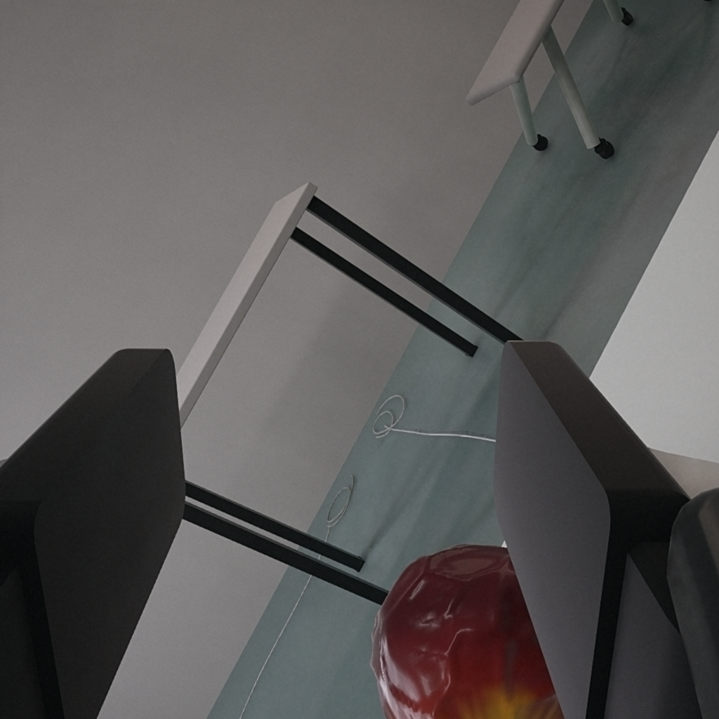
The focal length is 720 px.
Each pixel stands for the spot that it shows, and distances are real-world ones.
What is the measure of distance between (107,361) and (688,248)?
0.311m

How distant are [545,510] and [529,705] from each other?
174 mm

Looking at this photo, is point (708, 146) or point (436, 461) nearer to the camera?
point (708, 146)

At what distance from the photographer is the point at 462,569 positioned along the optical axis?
0.236 meters

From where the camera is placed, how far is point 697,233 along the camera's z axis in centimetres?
32.7

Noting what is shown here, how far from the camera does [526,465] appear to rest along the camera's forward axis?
7.1 centimetres

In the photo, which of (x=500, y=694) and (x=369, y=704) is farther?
(x=369, y=704)

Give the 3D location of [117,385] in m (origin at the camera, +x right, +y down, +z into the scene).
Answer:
(-0.023, 0.003, 0.069)

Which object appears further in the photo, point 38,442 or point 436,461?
point 436,461

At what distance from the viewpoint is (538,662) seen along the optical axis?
21.3 cm

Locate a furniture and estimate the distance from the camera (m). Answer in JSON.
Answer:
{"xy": [533, 14], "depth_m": 1.781}

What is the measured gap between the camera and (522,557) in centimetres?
7.3

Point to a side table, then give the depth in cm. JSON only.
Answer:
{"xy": [269, 235], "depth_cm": 173.7}

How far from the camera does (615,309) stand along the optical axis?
65.31 inches

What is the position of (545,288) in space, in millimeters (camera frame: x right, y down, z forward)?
(512, -196, 1994)

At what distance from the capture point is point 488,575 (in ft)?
0.754

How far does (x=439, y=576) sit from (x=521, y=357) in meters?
0.174

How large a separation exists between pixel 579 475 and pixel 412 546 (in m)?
1.926

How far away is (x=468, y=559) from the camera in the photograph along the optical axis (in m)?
0.240
